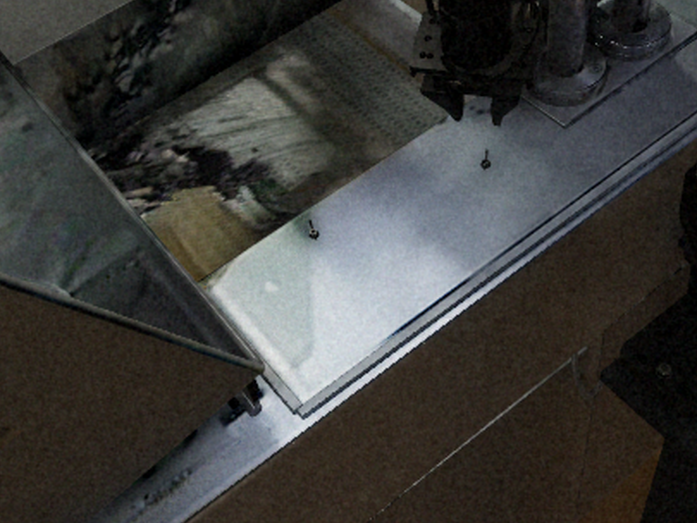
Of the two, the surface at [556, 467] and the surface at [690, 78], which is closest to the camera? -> the surface at [690, 78]
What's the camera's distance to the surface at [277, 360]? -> around 30.8 inches
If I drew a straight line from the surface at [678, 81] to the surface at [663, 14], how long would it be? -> around 3.0 inches
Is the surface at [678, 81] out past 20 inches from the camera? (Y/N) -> Y
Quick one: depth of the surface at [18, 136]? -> around 35.6 inches
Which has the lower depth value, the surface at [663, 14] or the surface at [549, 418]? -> the surface at [663, 14]
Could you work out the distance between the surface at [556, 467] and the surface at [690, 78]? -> around 22.4 inches
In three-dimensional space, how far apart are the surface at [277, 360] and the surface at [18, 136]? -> around 13.9 inches
